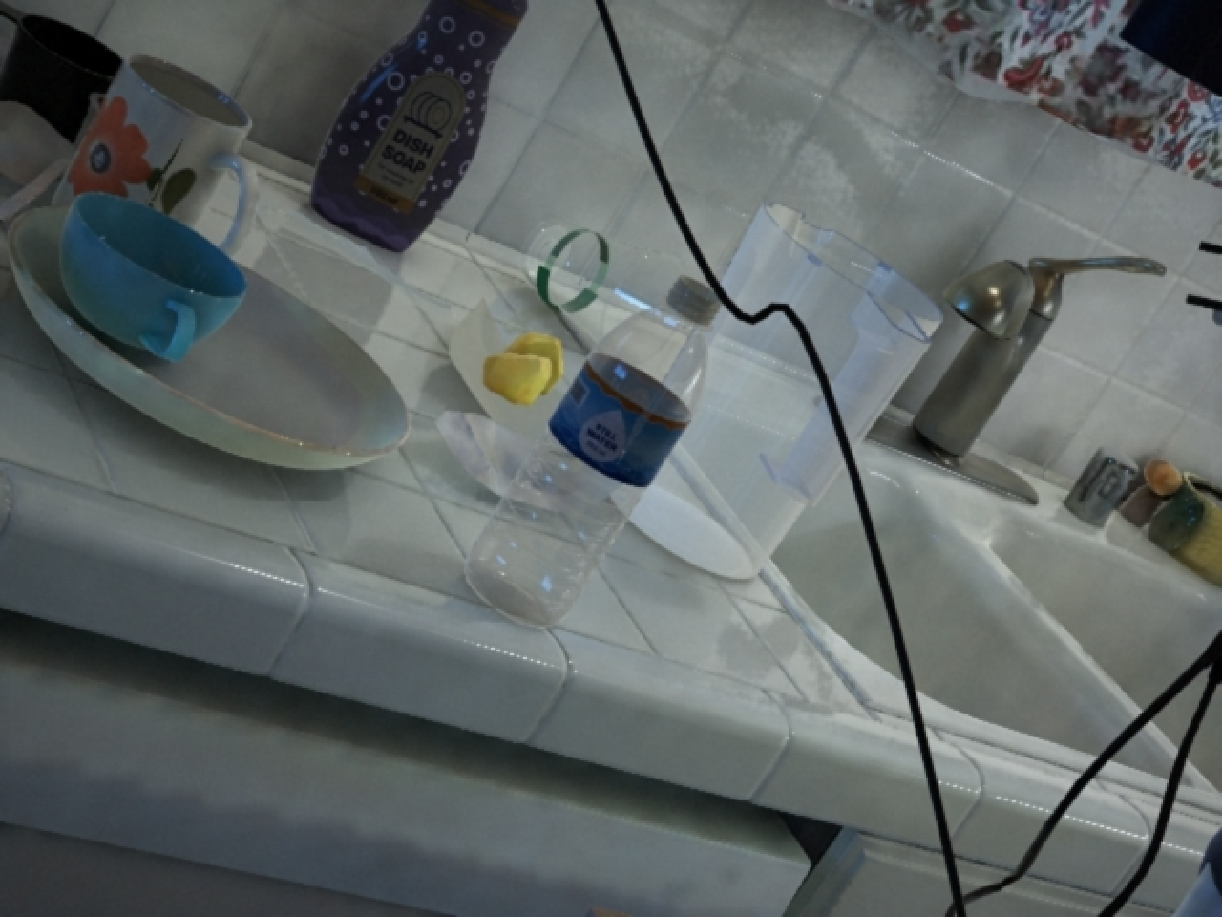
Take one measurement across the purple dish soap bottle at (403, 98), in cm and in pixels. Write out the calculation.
Actual size: about 9.3 cm
Edge pixels: (361, 77), (479, 137)
Apparent size = sqrt((479 - 361)^2 + (137 - 77)^2) = 132 px
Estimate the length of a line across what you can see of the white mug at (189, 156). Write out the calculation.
Actual size: about 10.1 cm
Edge pixels: (89, 127), (257, 176)
Apparent size = sqrt((257 - 89)^2 + (176 - 127)^2) = 175 px
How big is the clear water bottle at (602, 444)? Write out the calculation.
Actual size: about 19.9 cm
Edge pixels: (497, 611), (704, 286)
Apparent size = sqrt((704 - 497)^2 + (611 - 286)^2) = 385 px
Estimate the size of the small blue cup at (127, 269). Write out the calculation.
Actual size: about 9.5 cm
Edge pixels: (61, 236), (226, 319)
Apparent size = sqrt((226 - 61)^2 + (319 - 236)^2) = 185 px
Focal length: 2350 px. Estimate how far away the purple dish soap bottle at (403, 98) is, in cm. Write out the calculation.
Depth = focal length * actual size / apparent size = 2350 * 9.3 / 132 = 165.6 cm
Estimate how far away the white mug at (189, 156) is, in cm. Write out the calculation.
Depth = focal length * actual size / apparent size = 2350 * 10.1 / 175 = 135.6 cm
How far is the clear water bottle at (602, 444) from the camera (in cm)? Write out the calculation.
Depth = focal length * actual size / apparent size = 2350 * 19.9 / 385 = 121.5 cm
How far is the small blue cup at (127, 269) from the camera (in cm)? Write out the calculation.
Depth = focal length * actual size / apparent size = 2350 * 9.5 / 185 = 120.7 cm
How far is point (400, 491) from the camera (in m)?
1.292
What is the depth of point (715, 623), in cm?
138.2
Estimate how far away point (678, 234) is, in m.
1.880
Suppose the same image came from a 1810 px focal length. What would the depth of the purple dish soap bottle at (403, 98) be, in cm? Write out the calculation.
Depth = focal length * actual size / apparent size = 1810 * 9.3 / 132 = 127.5 cm
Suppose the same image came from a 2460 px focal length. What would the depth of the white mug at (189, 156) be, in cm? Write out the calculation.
Depth = focal length * actual size / apparent size = 2460 * 10.1 / 175 = 142.0 cm
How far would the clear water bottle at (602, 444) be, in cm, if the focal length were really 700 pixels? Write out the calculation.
Depth = focal length * actual size / apparent size = 700 * 19.9 / 385 = 36.2 cm
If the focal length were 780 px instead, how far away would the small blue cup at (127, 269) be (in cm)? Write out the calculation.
Depth = focal length * actual size / apparent size = 780 * 9.5 / 185 = 40.1 cm
